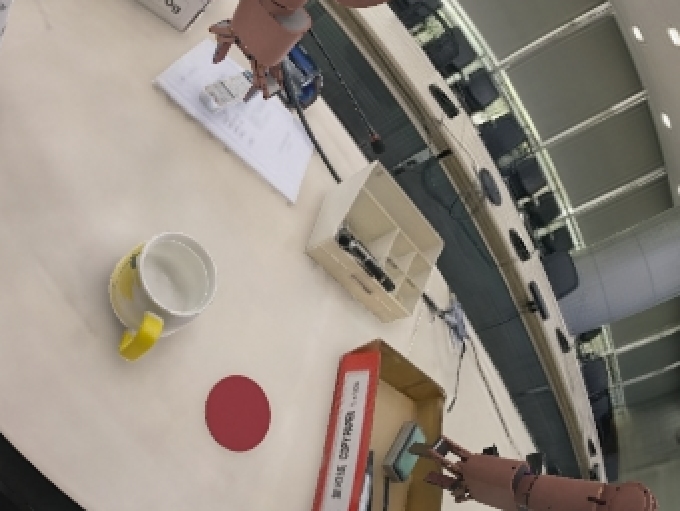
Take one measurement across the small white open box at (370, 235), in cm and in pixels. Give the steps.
Real size: about 25.3 cm
Opposite edges: (327, 191), (424, 289)
Apparent size = sqrt((424 - 327)^2 + (289 - 191)^2) = 138 px
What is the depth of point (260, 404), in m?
0.426
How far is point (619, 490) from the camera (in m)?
0.241
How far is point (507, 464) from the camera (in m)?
0.359
